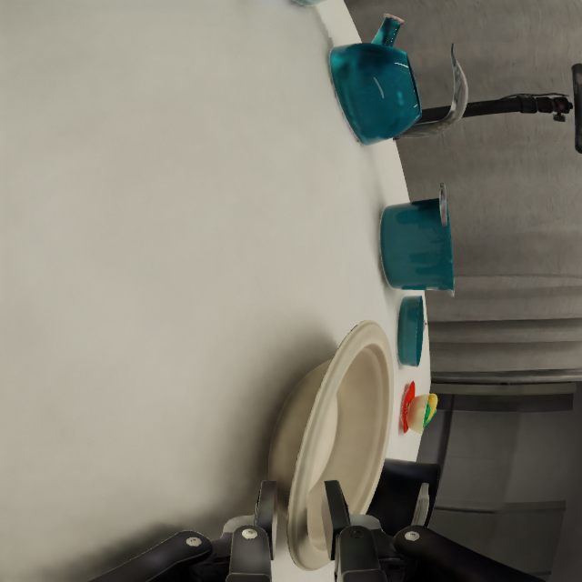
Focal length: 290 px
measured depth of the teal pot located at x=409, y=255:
29.6cm
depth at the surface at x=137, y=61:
7.3cm
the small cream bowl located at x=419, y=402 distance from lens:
45.7cm
